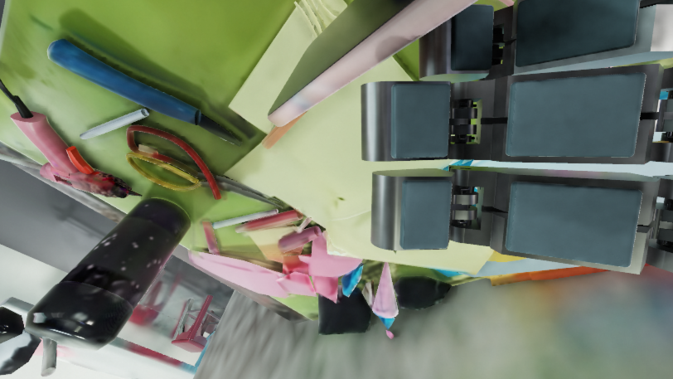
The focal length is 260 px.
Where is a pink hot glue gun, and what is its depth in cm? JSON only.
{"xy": [68, 162], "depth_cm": 33.7}
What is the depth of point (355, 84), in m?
0.244
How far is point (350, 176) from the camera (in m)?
0.315
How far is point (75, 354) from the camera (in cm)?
117.5
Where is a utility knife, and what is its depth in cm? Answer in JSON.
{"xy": [68, 61], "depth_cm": 25.4}
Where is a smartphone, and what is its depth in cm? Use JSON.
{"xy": [390, 21], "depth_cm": 8.1}
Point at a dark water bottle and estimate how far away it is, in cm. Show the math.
Position in the image: (114, 273)
Opposite edges: (63, 279), (109, 343)
Size in pixels = √((109 - 63)² + (343 - 279)²) = 79 px
True size ≈ 8.6 cm
Depth = focal length × true size / size in pixels = 260 × 8.6 / 79 = 28.3 cm
